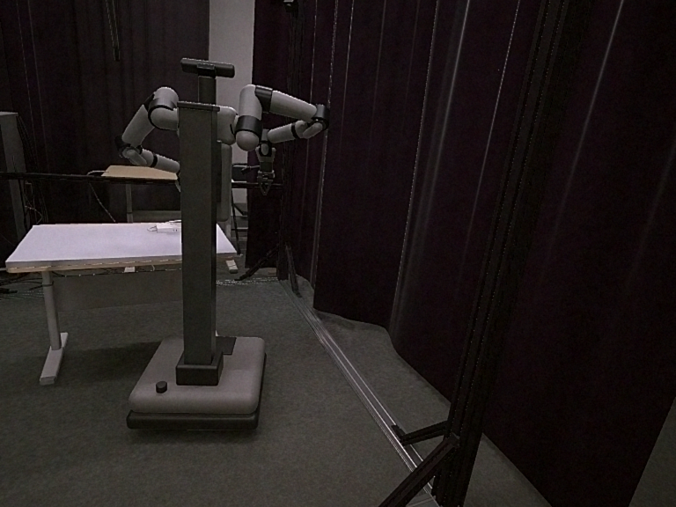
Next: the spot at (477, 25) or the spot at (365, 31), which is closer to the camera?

the spot at (477, 25)

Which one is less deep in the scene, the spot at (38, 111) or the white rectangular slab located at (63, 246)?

the white rectangular slab located at (63, 246)

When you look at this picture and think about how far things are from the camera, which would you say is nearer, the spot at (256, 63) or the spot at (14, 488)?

the spot at (14, 488)

